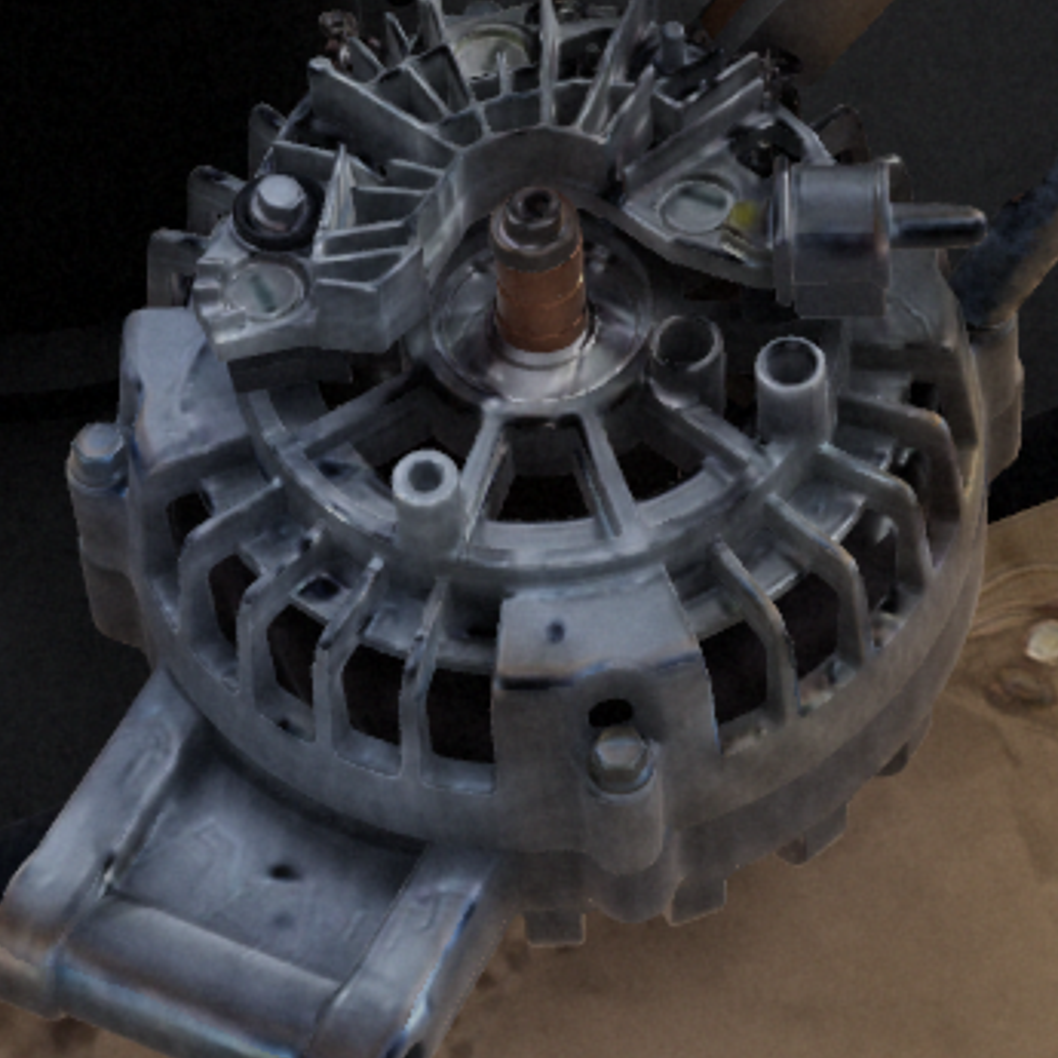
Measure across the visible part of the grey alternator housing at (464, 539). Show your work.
Physical span ≈ 12.8 cm
Endpoints: (120, 401), (928, 726)
Span in pixels = sqrt((928 - 120)^2 + (726 - 401)^2) = 871 px
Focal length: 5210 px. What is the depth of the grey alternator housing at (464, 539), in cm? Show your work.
Depth = focal length * physical span / span in pixels = 5210 * 12.8 / 871 = 76.6 cm
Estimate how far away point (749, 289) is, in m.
0.748
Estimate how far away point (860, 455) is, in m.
0.752
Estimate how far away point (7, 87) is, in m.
1.161
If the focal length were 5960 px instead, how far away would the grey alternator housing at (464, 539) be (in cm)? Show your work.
Depth = focal length * physical span / span in pixels = 5960 * 12.8 / 871 = 87.6 cm
